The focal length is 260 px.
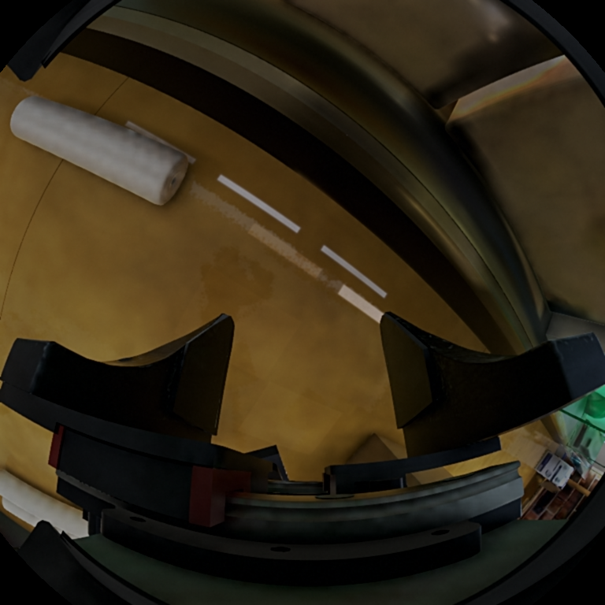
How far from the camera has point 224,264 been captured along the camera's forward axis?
295 millimetres

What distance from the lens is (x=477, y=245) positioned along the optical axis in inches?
5.97

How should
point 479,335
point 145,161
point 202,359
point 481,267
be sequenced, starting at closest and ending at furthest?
1. point 202,359
2. point 481,267
3. point 145,161
4. point 479,335

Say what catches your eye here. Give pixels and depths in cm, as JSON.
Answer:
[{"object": "white roll", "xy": [110, 151], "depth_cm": 18.1}]

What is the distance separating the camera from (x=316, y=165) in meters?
0.256

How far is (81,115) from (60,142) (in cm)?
3.8

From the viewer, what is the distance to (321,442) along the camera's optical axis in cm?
38.1

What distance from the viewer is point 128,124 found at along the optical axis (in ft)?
0.736

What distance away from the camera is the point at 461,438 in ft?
0.198

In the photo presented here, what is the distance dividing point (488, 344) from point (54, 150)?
2.510 ft

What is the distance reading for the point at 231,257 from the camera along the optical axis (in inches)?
11.68

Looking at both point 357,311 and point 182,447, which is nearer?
point 182,447

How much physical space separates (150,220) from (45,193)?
0.179 m

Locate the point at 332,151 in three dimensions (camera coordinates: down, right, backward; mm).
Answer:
(-140, 27, -214)

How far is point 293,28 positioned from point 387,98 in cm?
7.1

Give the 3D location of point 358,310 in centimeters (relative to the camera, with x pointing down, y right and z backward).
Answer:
(1.1, 7.7, -35.6)

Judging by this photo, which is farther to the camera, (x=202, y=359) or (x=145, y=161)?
(x=145, y=161)

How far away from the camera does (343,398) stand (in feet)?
1.233
